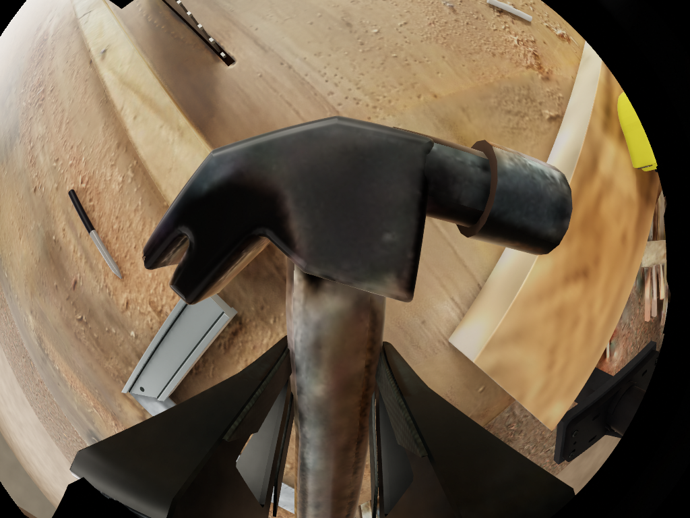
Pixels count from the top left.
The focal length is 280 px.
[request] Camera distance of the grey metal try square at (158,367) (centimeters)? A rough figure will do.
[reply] About 20 centimeters
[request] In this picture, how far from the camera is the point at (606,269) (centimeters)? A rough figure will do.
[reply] About 17 centimeters
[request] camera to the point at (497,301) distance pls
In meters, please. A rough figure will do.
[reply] About 0.19 meters
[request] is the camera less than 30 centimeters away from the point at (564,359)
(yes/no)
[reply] Yes
